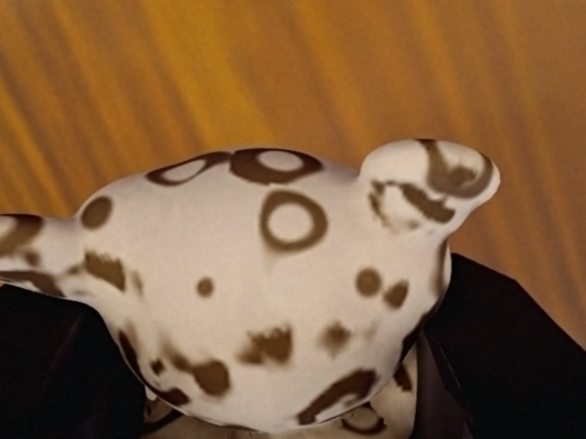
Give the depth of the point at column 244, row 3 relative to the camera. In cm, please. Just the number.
16.5

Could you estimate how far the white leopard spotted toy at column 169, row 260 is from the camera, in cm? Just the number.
7.6

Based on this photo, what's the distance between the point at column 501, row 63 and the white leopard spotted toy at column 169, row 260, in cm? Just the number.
11.4

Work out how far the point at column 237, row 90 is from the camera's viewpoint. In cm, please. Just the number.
17.1

